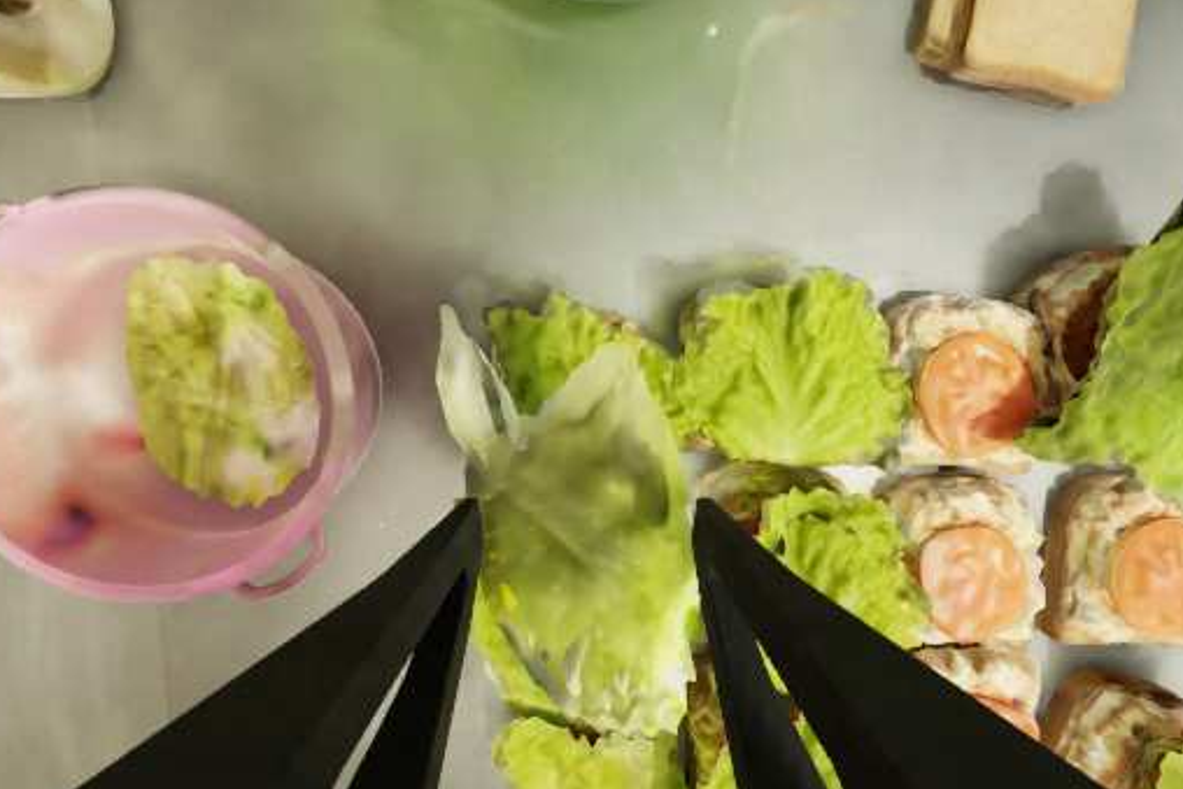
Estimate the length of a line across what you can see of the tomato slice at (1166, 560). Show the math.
Actual size ≈ 6.4 cm
Endpoints: (1166, 514), (1166, 637)
Size in pixels = 637 − 514 = 123 px
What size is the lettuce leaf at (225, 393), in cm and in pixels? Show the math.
Actual size ≈ 11.4 cm
Endpoints: (197, 263), (250, 502)
Size in pixels = √((250 − 197)² + (502 − 263)²) = 245 px
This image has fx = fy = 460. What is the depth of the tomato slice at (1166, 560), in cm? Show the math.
Distance from the camera = focal length × actual size ÷ size in pixels = 460 × 6.4 ÷ 123 = 23.9 cm
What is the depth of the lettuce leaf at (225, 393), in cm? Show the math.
Distance from the camera = focal length × actual size ÷ size in pixels = 460 × 11.4 ÷ 245 = 21.4 cm
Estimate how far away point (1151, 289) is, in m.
0.215
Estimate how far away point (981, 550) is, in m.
0.238
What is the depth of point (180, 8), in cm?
24.9
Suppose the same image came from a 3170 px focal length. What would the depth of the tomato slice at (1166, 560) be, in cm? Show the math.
Distance from the camera = focal length × actual size ÷ size in pixels = 3170 × 6.4 ÷ 123 = 164.9 cm
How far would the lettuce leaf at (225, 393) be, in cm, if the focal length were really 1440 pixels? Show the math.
Distance from the camera = focal length × actual size ÷ size in pixels = 1440 × 11.4 ÷ 245 = 67.0 cm
